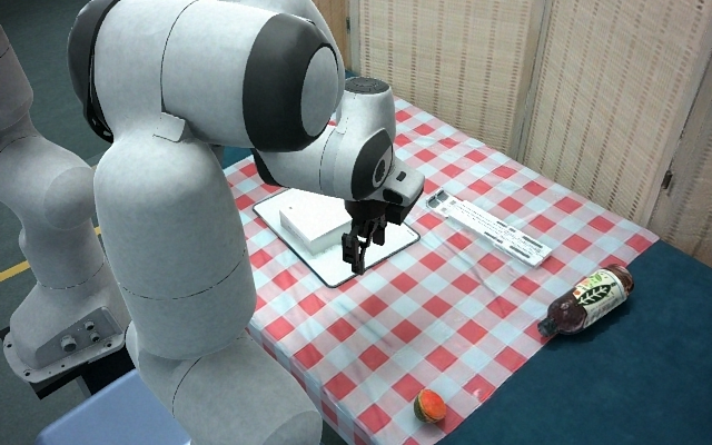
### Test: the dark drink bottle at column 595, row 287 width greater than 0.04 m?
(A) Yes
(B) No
A

